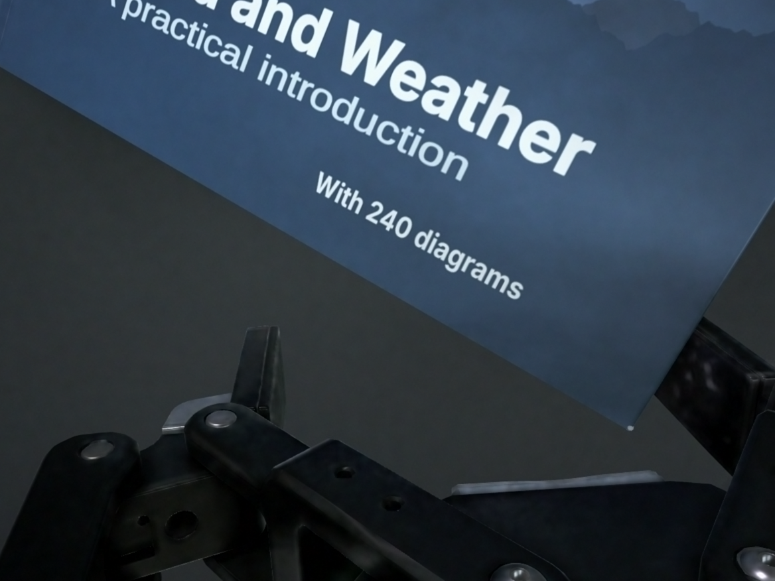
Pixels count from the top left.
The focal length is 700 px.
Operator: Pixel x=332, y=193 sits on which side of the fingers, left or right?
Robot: left
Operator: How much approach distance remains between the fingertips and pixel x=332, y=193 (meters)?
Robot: about 0.006 metres
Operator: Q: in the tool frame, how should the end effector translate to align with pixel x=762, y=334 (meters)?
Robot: right 0.200 metres, down 0.082 metres
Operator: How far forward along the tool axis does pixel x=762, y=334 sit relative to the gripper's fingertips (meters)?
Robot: about 0.174 metres
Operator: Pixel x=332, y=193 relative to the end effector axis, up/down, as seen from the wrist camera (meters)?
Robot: up 0.034 metres
